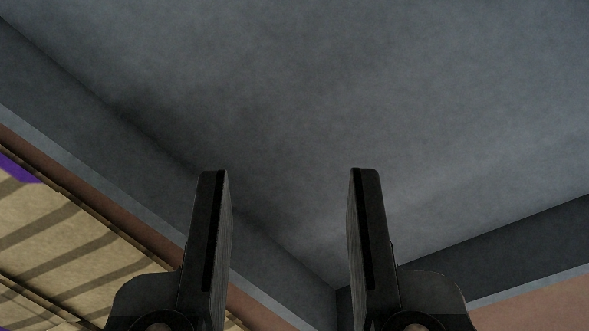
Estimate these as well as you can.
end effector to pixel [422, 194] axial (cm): 9
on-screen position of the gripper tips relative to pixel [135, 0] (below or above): below
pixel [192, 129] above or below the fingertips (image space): above
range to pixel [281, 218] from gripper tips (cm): 14
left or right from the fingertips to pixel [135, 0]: left
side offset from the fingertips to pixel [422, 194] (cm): right 6
